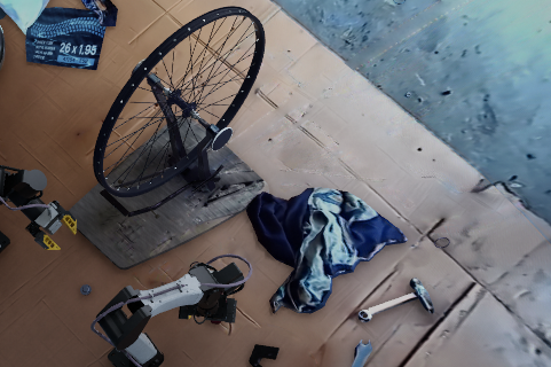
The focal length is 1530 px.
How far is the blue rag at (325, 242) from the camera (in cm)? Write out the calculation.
Actual size ≈ 33.2 cm
Edges: (272, 256), (394, 225)
Size in pixels = √((394 − 272)² + (256 − 225)²) = 126 px
Depth = focal length × actual size / size in pixels = 1530 × 33.2 / 126 = 403.1 cm
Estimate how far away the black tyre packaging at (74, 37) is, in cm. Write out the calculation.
Actual size ≈ 22.5 cm
Edges: (26, 32), (102, 41)
Size in pixels = √((102 − 26)² + (41 − 32)²) = 77 px
Depth = focal length × actual size / size in pixels = 1530 × 22.5 / 77 = 447.1 cm
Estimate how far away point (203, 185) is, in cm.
406.4
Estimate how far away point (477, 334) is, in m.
3.954
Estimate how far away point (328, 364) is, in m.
3.930
